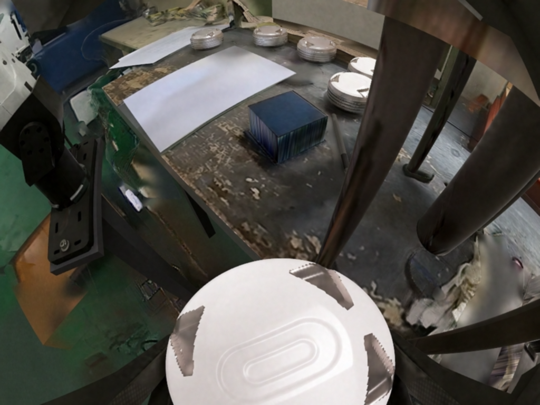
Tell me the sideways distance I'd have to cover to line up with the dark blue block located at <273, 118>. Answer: Left by 0.3cm
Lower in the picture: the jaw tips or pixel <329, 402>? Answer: Pixel <329, 402>
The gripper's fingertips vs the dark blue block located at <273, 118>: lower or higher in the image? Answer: Lower
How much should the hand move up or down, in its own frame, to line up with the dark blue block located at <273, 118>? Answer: Up by 8.8cm
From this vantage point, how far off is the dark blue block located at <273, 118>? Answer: 27.5cm
